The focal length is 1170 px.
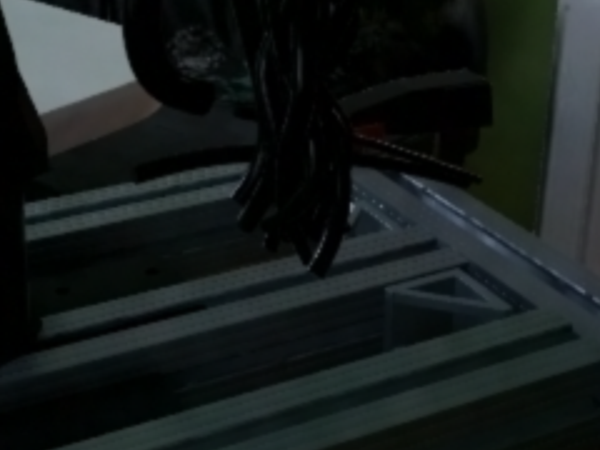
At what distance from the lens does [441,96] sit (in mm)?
617

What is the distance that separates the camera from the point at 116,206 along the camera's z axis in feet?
1.832

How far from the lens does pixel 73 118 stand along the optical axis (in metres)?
0.827

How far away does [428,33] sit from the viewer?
125.4 centimetres

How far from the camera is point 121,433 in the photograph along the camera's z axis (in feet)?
1.269

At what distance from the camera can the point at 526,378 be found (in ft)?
1.377

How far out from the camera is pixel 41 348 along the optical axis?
442mm

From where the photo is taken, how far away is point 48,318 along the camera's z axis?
45.7 centimetres

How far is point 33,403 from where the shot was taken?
427 mm
